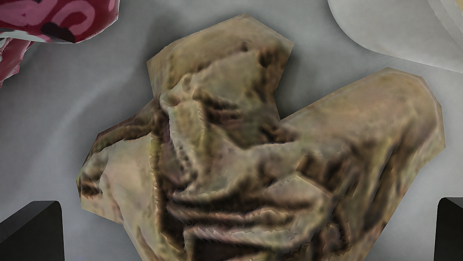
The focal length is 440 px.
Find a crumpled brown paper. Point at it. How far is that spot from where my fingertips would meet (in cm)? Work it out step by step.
Where the fingertips would meet: at (247, 221), depth ~ 11.5 cm
Crumpled brown paper: at (314, 202), depth ~ 11.8 cm
Ahead = object depth - fingertip depth = 11.8 - 11.5 = 0.3 cm
Right of the fingertips ~ 1.8 cm
Down from the fingertips ~ -0.5 cm
Total distance = sqrt(ahead**2 + right**2 + down**2) = sqrt(0.3**2 + 1.8**2 + (-0.5)**2) = 1.9 cm
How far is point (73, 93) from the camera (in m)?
0.165
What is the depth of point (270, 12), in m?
0.161
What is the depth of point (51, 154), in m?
0.168
